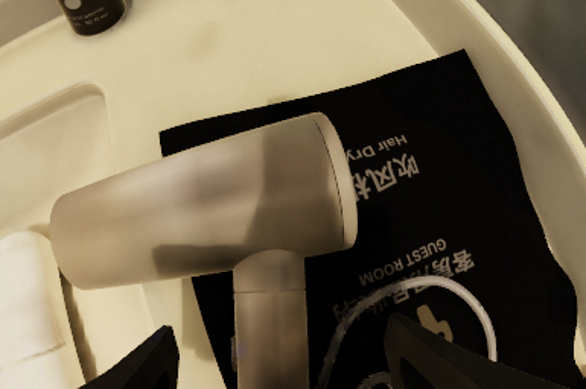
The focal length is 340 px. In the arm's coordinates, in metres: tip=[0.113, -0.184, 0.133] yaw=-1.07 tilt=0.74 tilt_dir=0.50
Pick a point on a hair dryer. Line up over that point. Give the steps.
Hair dryer: pixel (306, 183)
Going straight down, the gripper lands at: (278, 333)
Gap right in the picture ≈ 0.015 m
Gap up in the picture ≈ 0.060 m
Picture right, in the arm's axes = (cos(yaw), sin(yaw)) = (cos(-1.07), sin(-1.07)) = (0.480, -0.877)
Picture up, in the arm's axes = (-sin(yaw), cos(yaw)) = (0.877, 0.480)
Move = gap right × picture right + gap up × picture up = 0.015 × (0.480, -0.877) + 0.060 × (0.877, 0.480) = (0.060, 0.016) m
Goal = tip + move = (0.113, -0.184) + (0.060, 0.016) = (0.173, -0.168) m
Distance to move = √(0.060² + 0.016²) = 0.062 m
Already lined up (within 0.02 m)? 0.062 ≥ 0.02, so no
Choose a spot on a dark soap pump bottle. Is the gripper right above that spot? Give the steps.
Dark soap pump bottle: pixel (96, 2)
Going straight down, the gripper lands at: (278, 333)
Gap right in the picture ≈ -0.142 m
Gap up in the picture ≈ 0.257 m
Picture right, in the arm's axes = (cos(yaw), sin(yaw)) = (cos(-1.07), sin(-1.07)) = (0.480, -0.877)
Picture up, in the arm's axes = (-sin(yaw), cos(yaw)) = (0.877, 0.480)
Move = gap right × picture right + gap up × picture up = -0.142 × (0.480, -0.877) + 0.257 × (0.877, 0.480) = (0.157, 0.248) m
Goal = tip + move = (0.113, -0.184) + (0.157, 0.248) = (0.270, 0.064) m
Distance to move = √(0.157² + 0.248²) = 0.294 m
Lined up (within 0.02 m)? 0.294 ≥ 0.02, so no
